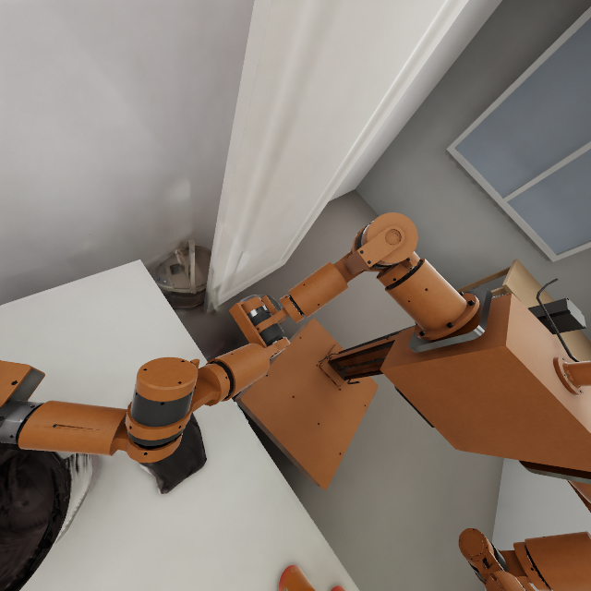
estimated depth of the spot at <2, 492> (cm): 43.5
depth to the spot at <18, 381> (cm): 26.7
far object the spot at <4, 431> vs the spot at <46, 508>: spot at <46, 508>
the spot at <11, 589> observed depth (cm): 26.9
